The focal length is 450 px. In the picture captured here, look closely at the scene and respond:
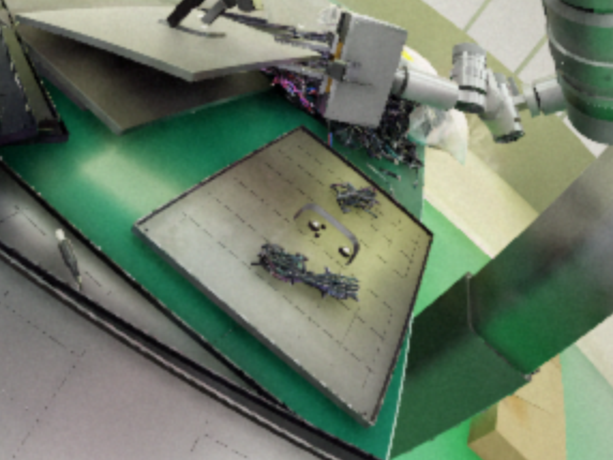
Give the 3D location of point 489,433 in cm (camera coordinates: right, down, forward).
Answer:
(72.4, 74.2, 150.3)

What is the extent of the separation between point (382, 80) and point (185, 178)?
0.321 meters

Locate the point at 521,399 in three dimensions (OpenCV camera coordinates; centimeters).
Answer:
(97.2, 70.3, 173.6)

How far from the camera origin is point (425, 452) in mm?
1417

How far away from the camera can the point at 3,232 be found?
26.4cm

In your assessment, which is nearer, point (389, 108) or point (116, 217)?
point (116, 217)

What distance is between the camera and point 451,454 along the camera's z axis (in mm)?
1481

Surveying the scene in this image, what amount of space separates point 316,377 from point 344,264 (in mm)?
171

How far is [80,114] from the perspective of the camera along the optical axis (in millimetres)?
416

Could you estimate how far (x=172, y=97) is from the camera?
494mm

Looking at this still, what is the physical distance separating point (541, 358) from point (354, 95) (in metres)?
0.467

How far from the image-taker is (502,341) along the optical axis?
60.5cm

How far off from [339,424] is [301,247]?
18.1cm

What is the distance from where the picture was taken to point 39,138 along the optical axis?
342mm

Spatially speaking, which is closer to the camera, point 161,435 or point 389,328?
point 161,435

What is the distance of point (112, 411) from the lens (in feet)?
0.576

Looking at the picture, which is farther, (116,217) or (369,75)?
(369,75)
